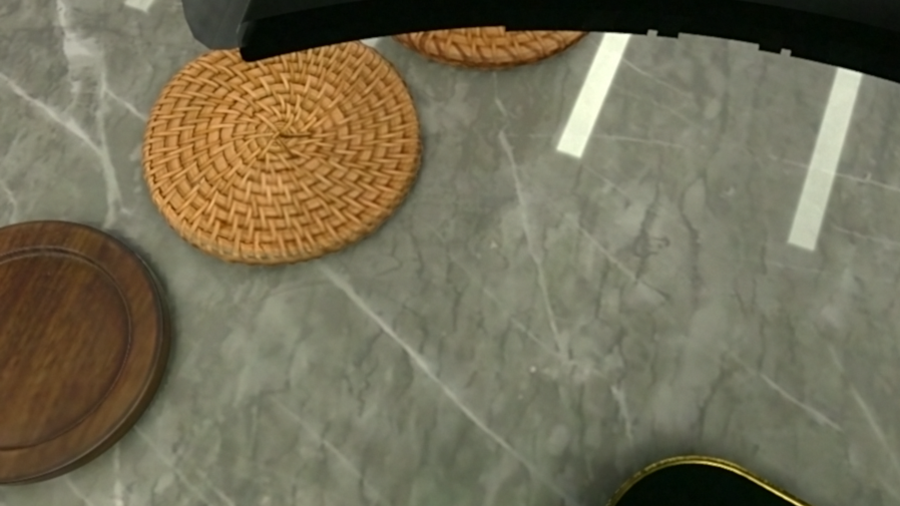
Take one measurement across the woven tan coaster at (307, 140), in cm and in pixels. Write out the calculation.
Physical span ≈ 10.1 cm
Edges: (141, 164), (422, 147)
Span in pixels = √((422 − 141)² + (164 − 147)²) = 282 px
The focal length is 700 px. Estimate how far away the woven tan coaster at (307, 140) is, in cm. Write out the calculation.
Distance = focal length × physical span ÷ span in pixels = 700 × 10.1 ÷ 282 = 25.1 cm
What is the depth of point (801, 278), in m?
0.25
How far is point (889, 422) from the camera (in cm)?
23.3
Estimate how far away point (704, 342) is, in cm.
24.0
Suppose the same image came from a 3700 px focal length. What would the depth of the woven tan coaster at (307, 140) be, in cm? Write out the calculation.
Distance = focal length × physical span ÷ span in pixels = 3700 × 10.1 ÷ 282 = 132.5 cm
